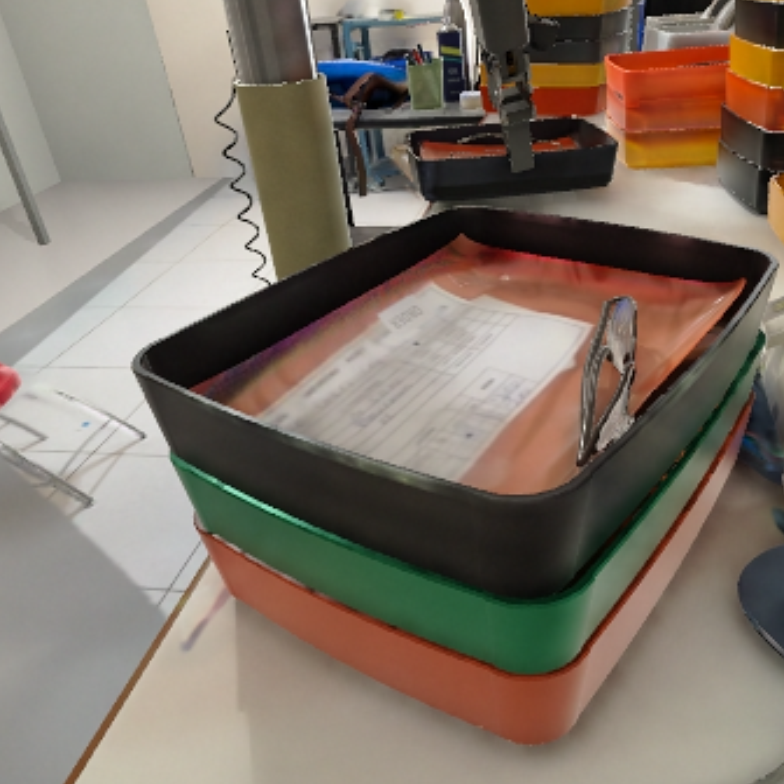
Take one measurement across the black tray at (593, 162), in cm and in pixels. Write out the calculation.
Real size: about 22.2 cm
Opposite edges: (410, 168), (618, 149)
Size in pixels = sqrt((618 - 410)^2 + (168 - 149)^2) = 209 px
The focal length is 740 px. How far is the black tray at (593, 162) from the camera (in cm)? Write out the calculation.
Depth = focal length * real size / size in pixels = 740 * 22.2 / 209 = 78.6 cm
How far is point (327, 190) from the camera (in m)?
1.345
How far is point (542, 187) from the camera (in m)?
0.796
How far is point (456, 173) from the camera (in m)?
0.774
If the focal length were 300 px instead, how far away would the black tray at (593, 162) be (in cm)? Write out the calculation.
Depth = focal length * real size / size in pixels = 300 * 22.2 / 209 = 31.9 cm
